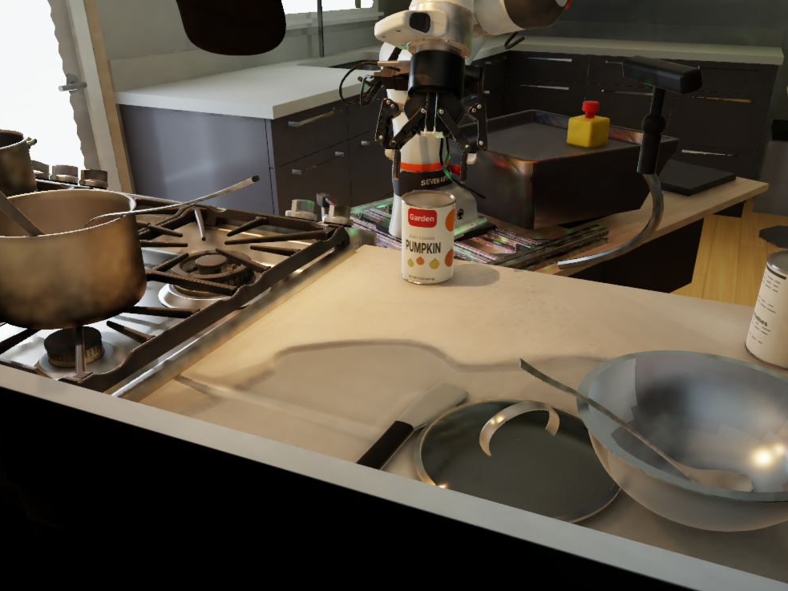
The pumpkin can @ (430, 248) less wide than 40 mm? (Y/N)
N

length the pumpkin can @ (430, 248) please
At its longest, the pumpkin can @ (430, 248) measures roughly 135 mm.

